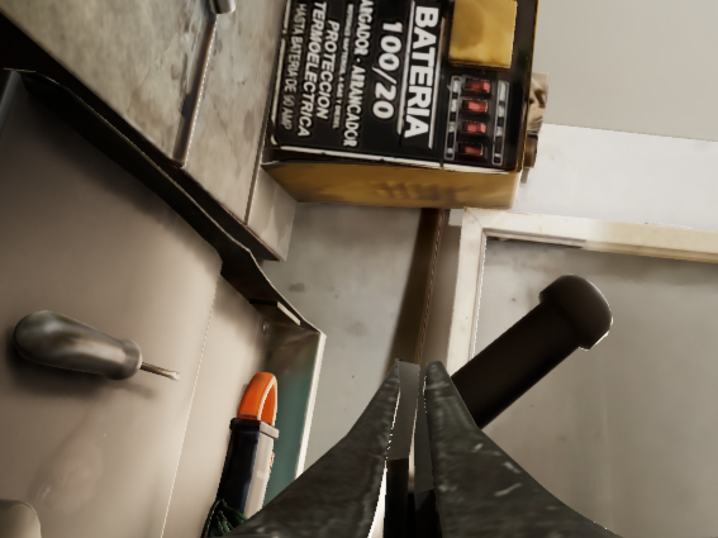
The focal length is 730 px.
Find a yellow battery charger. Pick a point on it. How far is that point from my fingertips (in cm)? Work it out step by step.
Where the fingertips would meet: pixel (415, 357), depth ≈ 13.9 cm
Yellow battery charger: pixel (402, 60), depth ≈ 77.2 cm
Forward = object depth - fingertip depth = 77.2 - 13.9 = 63.3 cm
Right of the fingertips ≈ -5.2 cm
Down from the fingertips ≈ -21.5 cm
Straight-line distance = sqrt(forward^2 + right^2 + down^2) = sqrt(63.3^2 + (-5.2)^2 + (-21.5)^2) = 67.1 cm
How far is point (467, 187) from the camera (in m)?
0.82
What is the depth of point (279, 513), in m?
0.08
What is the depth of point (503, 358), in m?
0.15
